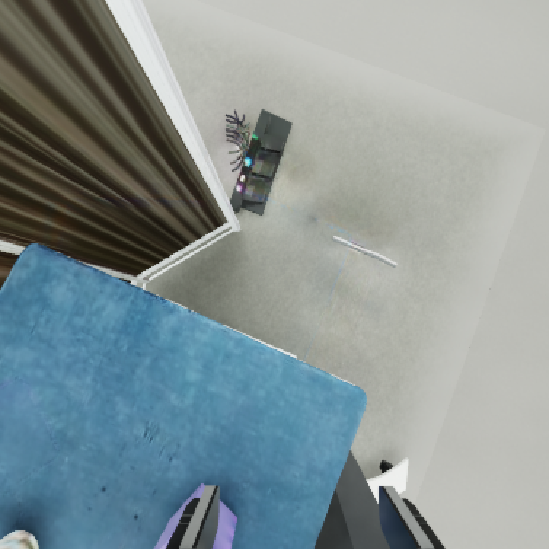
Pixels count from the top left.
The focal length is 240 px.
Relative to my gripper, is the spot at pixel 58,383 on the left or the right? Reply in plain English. Looks like left.
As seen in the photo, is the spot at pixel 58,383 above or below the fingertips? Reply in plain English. The spot at pixel 58,383 appears above the fingertips in the photo.
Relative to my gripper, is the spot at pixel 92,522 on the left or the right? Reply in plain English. Looks like left.
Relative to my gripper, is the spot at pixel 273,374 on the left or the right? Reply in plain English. Looks like left.
